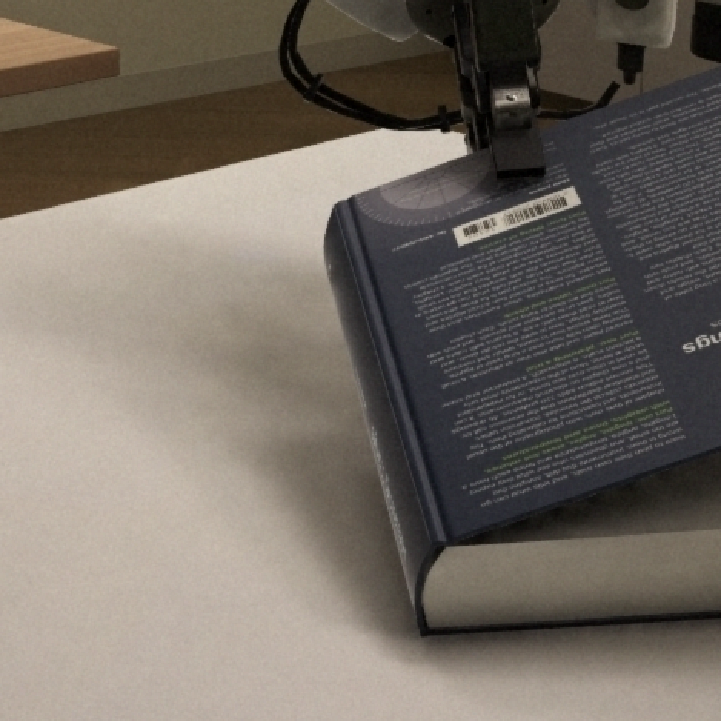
Based on this photo, what's the distance between the point at (434, 472) and the point at (489, 100) in cm?
24.1 centimeters
what depth is the point at (299, 154) at
Answer in cm.
159.4 centimeters
Please report the distance between the lens and the book at pixel (603, 474). Answer in cm.
88.7 centimeters
Distance of the point at (434, 472) from the lens in cm?
91.5 centimeters
Find the depth of the point at (280, 372). Answer in cm.
118.8 centimeters
